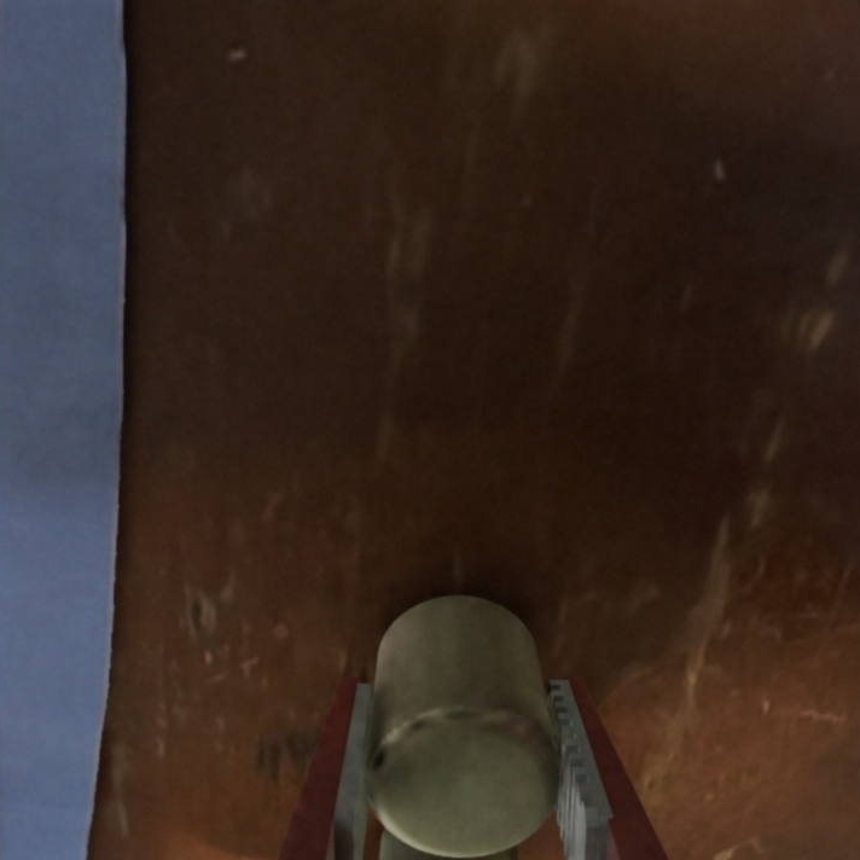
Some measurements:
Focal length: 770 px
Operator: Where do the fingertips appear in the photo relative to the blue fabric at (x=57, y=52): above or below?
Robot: below
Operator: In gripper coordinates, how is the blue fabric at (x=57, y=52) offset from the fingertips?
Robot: 7.4 cm to the left, 12.9 cm up, 1.4 cm forward
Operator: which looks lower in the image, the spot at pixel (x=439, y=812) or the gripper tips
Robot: the spot at pixel (x=439, y=812)
